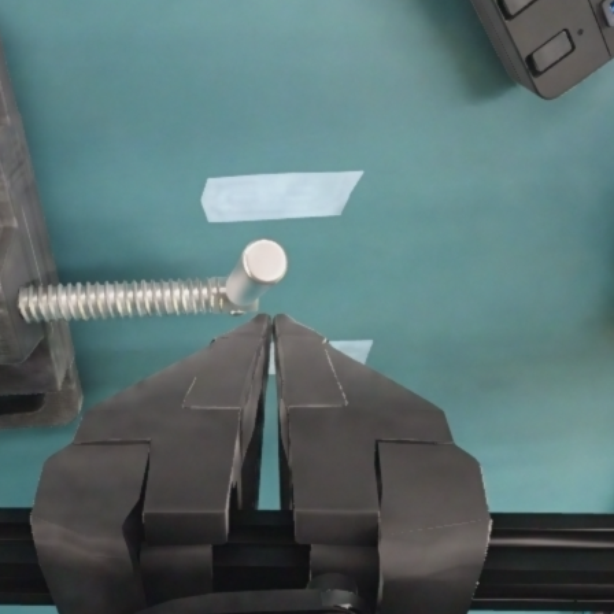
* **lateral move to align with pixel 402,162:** right: 0.047 meters
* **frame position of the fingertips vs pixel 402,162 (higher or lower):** lower
